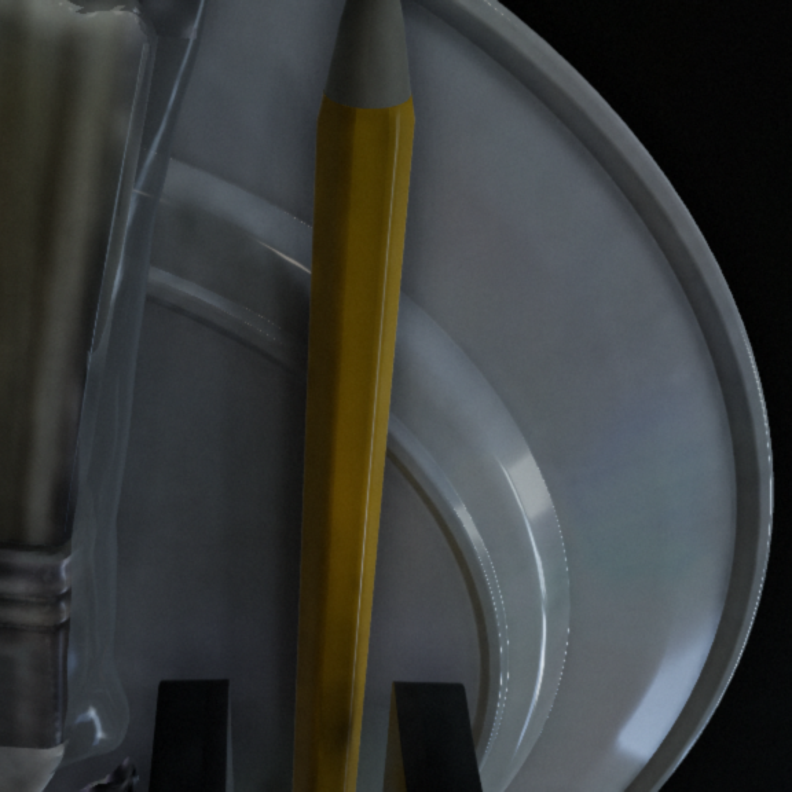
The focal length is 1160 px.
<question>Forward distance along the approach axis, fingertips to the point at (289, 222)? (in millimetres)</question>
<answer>14</answer>
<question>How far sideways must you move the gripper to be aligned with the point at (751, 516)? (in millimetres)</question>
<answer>right 50</answer>
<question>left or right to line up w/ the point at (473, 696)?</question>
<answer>right</answer>
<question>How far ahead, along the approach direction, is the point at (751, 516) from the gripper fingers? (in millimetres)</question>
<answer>19</answer>
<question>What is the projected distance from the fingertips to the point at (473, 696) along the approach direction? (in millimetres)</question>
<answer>9</answer>
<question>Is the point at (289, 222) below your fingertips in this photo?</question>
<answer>no</answer>
